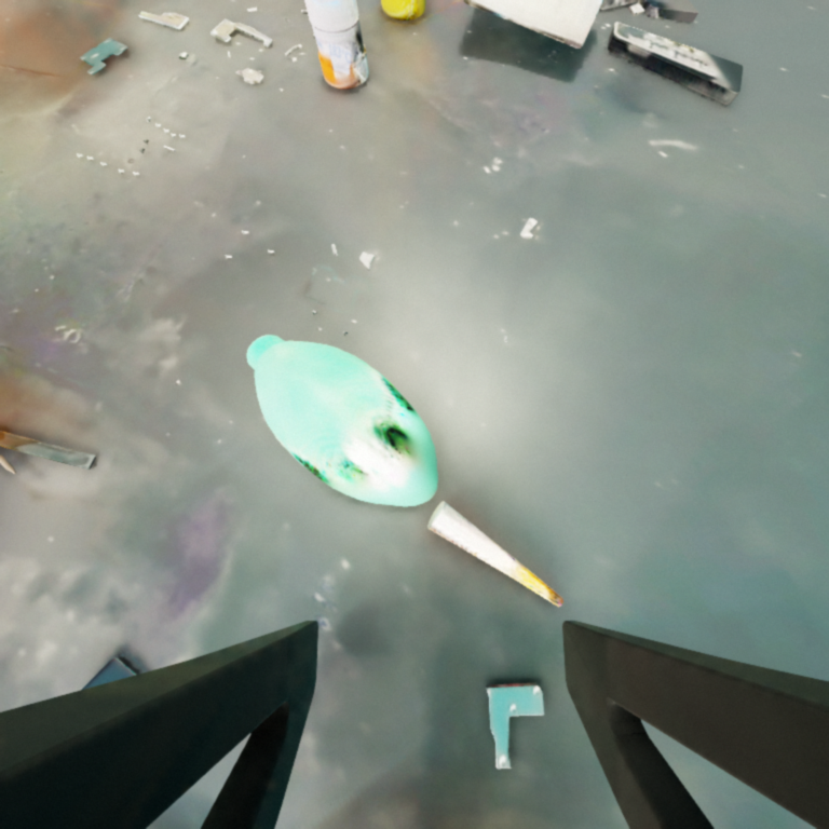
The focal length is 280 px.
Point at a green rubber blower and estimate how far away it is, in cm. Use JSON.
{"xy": [369, 458], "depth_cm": 10.8}
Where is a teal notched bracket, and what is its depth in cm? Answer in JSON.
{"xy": [106, 45], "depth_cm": 21.0}
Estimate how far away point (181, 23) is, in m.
0.217
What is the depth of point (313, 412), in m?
0.105
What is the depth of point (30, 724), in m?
0.022
